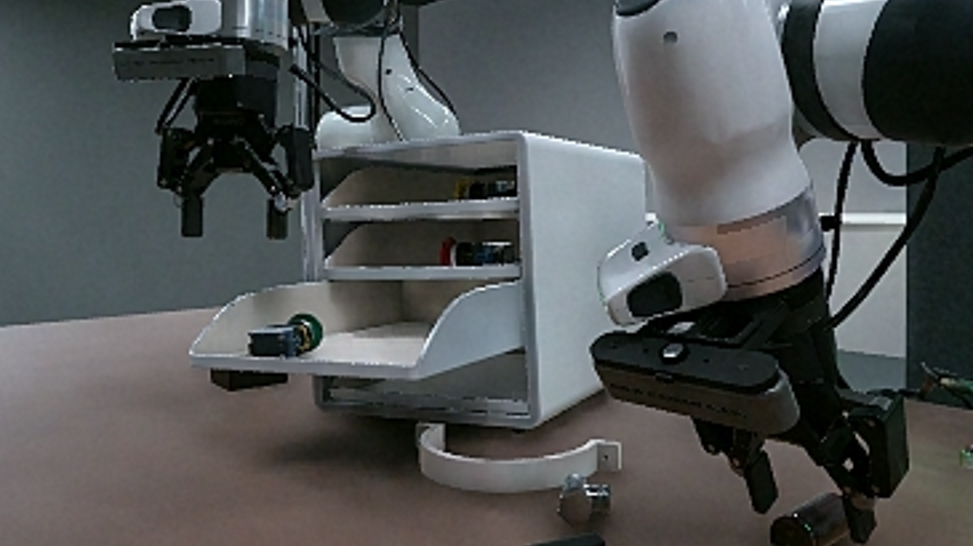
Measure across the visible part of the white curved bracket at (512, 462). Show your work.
Physical span ≈ 14.6 cm
Edge pixels: (421, 454), (594, 471)
Span in the image = √((594 − 421)² + (471 − 454)²) = 174 px
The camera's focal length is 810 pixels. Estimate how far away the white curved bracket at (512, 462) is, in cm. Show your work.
Distance = focal length × physical span / span in the image = 810 × 14.6 / 174 = 68.0 cm
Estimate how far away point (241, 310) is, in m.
0.80
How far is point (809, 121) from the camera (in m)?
0.45
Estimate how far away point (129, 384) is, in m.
1.07
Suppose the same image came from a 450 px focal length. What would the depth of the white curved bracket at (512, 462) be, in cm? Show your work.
Distance = focal length × physical span / span in the image = 450 × 14.6 / 174 = 37.8 cm
